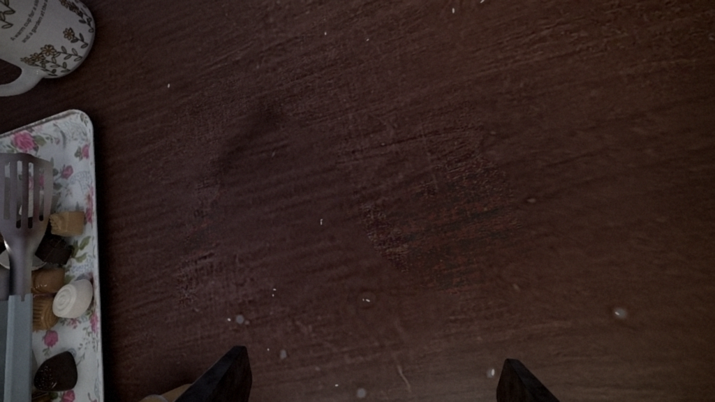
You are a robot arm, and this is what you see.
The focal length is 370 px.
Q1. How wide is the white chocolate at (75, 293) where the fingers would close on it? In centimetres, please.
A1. 3.1 centimetres

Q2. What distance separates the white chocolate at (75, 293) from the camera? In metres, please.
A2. 0.312 metres

